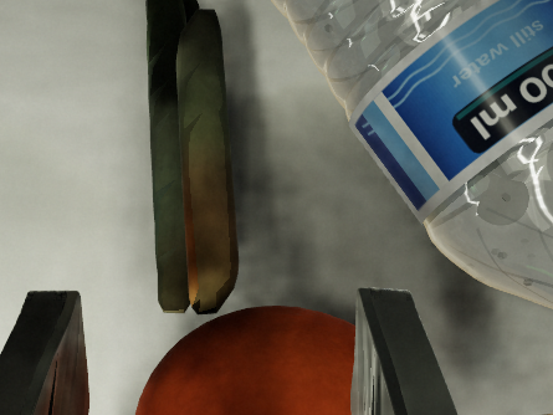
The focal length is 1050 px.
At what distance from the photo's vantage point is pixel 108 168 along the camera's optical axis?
308mm

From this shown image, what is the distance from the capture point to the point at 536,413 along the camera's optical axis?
29.9 cm

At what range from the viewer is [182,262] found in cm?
25.7

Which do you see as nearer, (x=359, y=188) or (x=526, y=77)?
(x=526, y=77)

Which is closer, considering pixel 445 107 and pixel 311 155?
pixel 445 107

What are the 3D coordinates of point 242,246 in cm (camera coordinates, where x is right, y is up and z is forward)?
(-1.0, -1.1, 30.5)

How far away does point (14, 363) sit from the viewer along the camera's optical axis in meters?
0.121

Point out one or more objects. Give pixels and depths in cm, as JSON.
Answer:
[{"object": "clear plastic bottle", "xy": [462, 139], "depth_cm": 25.7}]

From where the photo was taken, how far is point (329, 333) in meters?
0.246

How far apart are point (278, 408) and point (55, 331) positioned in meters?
0.109

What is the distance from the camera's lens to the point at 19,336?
0.126 m

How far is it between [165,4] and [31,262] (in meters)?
0.083

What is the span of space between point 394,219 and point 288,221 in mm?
31

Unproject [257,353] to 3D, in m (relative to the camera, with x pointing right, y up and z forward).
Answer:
(-0.004, -0.033, 0.238)

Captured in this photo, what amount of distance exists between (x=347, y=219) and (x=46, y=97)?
9.6cm

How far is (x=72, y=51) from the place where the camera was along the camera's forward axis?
0.316 metres

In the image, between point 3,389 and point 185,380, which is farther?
point 185,380

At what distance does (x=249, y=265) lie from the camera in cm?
30.3
